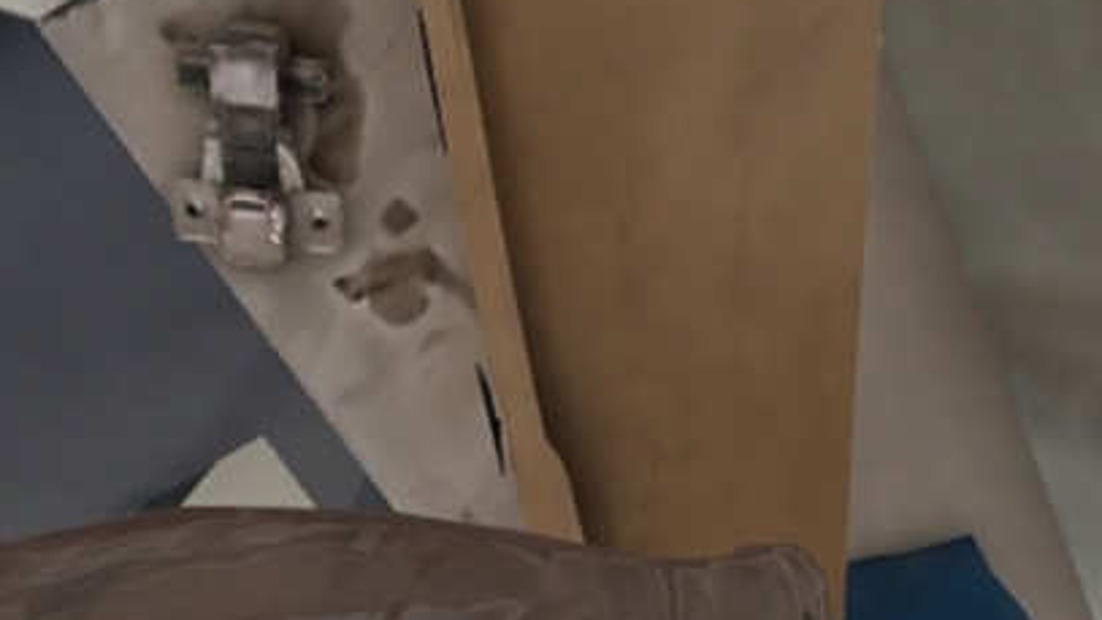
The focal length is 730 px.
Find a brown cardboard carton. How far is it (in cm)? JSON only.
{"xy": [656, 236], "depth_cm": 15.9}
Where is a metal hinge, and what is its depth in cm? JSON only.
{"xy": [285, 223], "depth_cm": 26.6}
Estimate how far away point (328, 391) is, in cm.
29.9
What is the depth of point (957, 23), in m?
0.249
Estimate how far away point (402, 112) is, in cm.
27.6
